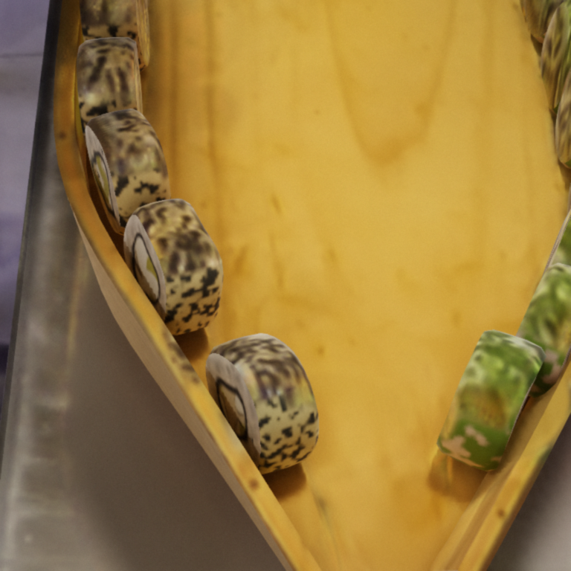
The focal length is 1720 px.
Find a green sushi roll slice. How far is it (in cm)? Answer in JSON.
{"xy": [495, 403], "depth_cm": 52.8}
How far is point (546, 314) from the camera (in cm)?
55.6
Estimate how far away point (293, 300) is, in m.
0.599
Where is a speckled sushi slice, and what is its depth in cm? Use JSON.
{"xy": [135, 172], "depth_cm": 58.4}
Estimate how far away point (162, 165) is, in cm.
58.7
